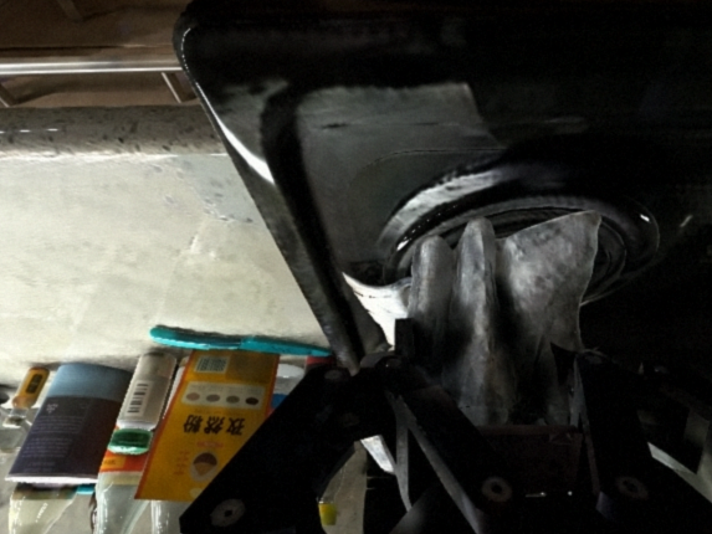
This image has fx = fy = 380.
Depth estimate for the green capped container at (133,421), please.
It's roughly 48.9 centimeters from the lens.
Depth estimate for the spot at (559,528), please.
It's roughly 6.1 centimeters from the lens.
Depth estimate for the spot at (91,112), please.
It's roughly 25.1 centimeters from the lens.
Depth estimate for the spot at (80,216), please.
It's roughly 30.4 centimeters from the lens.
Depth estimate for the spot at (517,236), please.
It's roughly 13.9 centimeters from the lens.
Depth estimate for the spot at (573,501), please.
It's roughly 6.6 centimeters from the lens.
